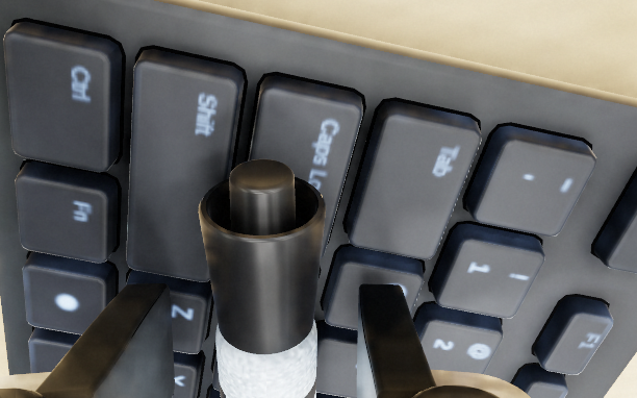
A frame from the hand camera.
Input: Point <22, 359> closer than point <292, 274>? Answer yes or no.
Output: No
Input: Point <320, 275> closer than point <329, 102>? Answer yes or no.
Output: No
Input: Does the gap between the lens and point <581, 227> exceed 4.6 cm? Answer yes or no.
Output: Yes
